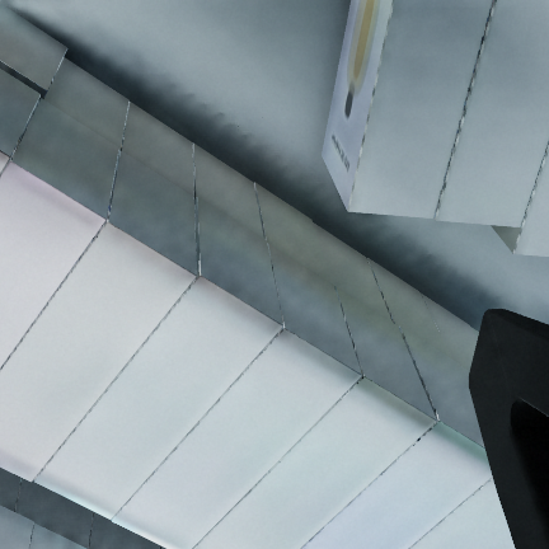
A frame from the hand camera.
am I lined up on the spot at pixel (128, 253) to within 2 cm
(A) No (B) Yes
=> A
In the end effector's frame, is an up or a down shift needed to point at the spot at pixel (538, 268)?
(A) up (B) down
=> B
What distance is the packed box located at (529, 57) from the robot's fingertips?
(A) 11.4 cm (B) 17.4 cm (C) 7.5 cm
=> B
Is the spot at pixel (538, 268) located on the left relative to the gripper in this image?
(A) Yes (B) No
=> B
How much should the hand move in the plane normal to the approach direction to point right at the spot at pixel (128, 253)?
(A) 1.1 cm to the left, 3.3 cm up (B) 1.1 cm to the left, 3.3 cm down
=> B
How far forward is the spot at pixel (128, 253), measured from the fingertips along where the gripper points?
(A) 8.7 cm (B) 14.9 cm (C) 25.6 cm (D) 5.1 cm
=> A
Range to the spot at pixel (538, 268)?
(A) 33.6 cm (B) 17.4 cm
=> A
